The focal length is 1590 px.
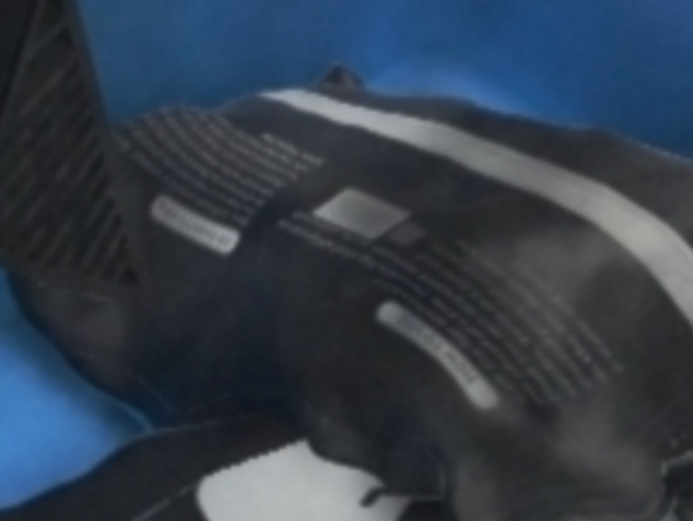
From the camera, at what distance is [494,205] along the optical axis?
0.24m

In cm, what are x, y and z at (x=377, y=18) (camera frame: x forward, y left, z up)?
(32.9, -0.7, 5.0)

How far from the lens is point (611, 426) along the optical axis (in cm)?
22.2

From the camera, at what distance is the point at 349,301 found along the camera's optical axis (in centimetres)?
24.5

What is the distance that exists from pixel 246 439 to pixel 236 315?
1.00 inches

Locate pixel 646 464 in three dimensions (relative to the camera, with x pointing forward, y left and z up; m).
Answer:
(0.219, -0.042, -0.028)

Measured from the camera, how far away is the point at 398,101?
0.28 m

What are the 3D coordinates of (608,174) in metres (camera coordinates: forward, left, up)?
(0.245, -0.041, 0.013)

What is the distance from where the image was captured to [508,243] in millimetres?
236

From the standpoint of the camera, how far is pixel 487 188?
24.6cm

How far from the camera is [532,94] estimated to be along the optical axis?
0.33 m

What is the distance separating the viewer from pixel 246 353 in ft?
0.82

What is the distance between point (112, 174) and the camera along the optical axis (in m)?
0.20
